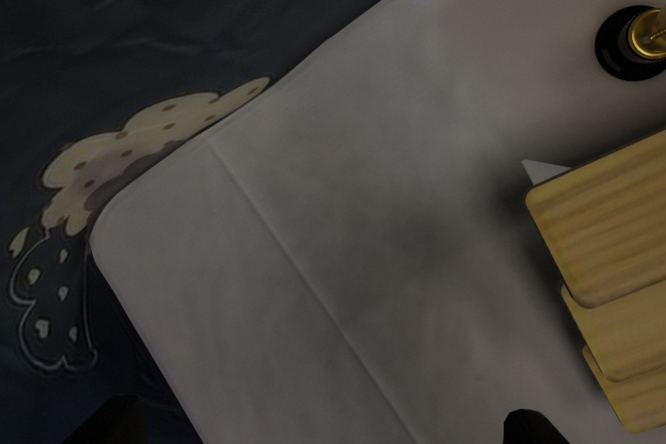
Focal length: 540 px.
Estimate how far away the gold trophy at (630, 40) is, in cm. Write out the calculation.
Real size ≈ 4.7 cm
Opposite edges: (630, 6), (630, 81)
Size in the image = 81 - 6 = 75 px
Depth = focal length * real size / size in the image = 540 * 4.7 / 75 = 33.8 cm
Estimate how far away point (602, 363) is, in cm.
26.7
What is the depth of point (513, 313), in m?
0.37
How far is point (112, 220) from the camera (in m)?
0.44
